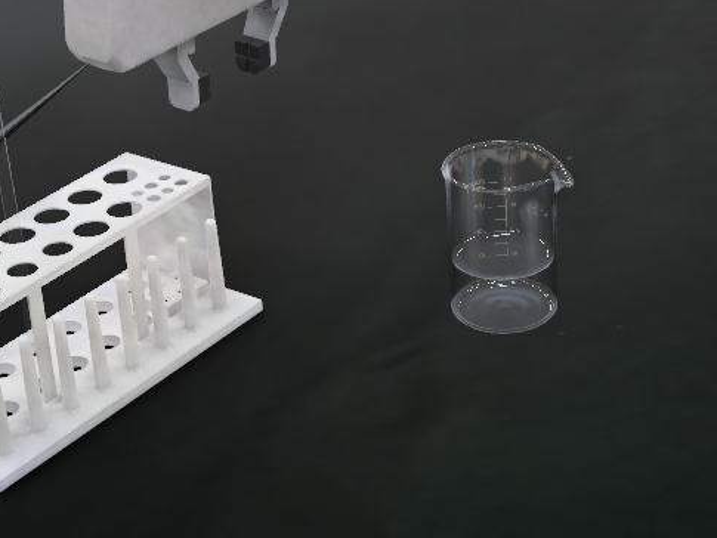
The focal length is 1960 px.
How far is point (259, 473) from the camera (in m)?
1.06
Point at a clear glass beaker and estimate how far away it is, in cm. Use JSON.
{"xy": [485, 213], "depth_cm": 113.5}
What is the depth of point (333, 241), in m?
1.29
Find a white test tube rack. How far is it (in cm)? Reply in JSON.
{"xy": [173, 297], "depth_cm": 120.8}
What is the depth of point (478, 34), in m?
1.60
